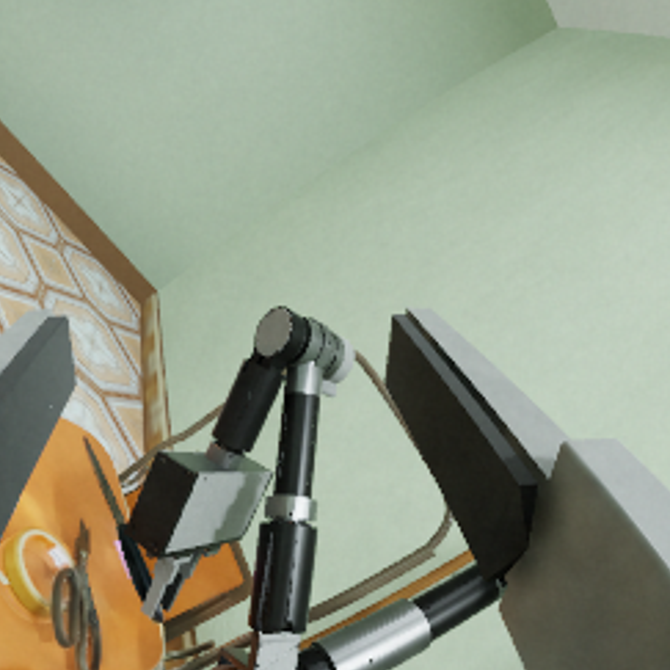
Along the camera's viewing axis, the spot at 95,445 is 0.727 m out.
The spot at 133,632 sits 0.528 m from the camera.
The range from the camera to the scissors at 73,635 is 0.390 m.
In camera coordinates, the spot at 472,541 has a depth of 0.054 m.
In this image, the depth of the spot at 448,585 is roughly 0.575 m.
